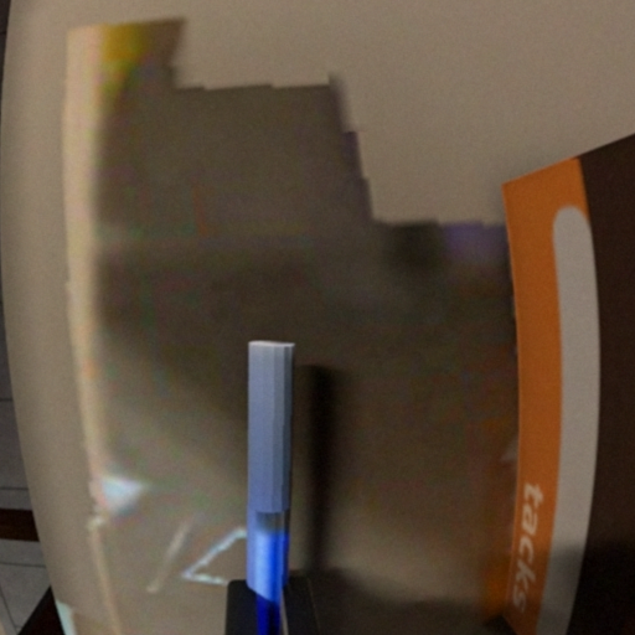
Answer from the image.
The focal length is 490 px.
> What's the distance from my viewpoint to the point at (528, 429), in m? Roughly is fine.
0.12 m
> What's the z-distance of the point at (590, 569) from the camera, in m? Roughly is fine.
0.09 m
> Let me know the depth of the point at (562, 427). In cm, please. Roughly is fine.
11 cm
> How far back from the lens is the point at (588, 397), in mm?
95 mm
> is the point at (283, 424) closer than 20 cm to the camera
yep
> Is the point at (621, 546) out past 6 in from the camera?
nope
